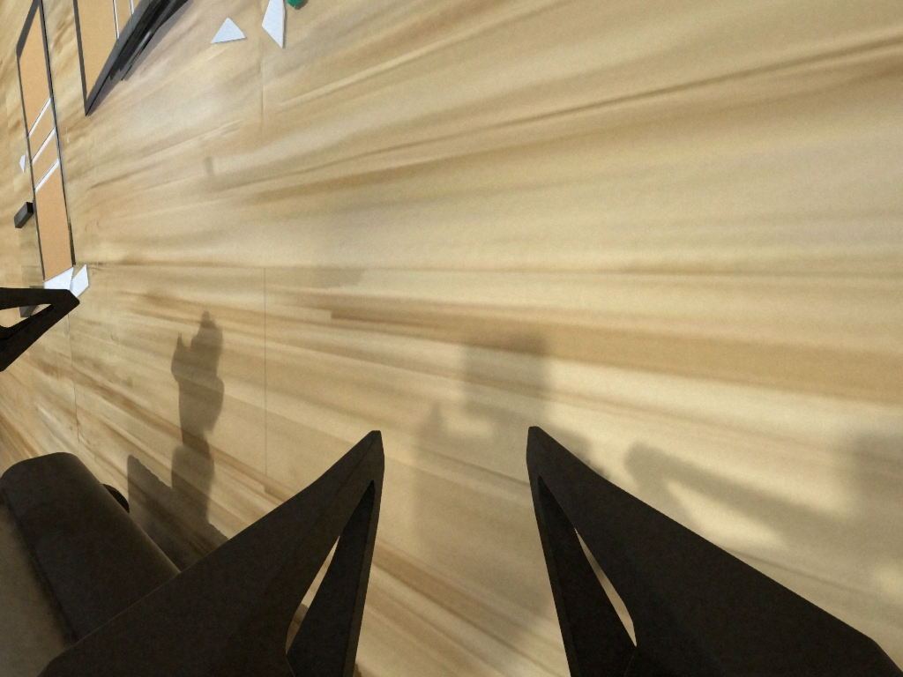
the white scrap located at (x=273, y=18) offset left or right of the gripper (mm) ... 136 left
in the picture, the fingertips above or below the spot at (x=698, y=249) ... below
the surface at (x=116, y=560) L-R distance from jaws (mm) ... 294 left
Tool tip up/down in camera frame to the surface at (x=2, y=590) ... down
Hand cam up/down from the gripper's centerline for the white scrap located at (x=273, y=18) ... up
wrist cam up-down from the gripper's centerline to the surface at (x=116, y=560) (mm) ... 229 down
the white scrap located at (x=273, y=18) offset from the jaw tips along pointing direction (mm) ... 265
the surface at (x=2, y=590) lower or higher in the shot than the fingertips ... lower
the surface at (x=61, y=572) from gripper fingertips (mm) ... 417
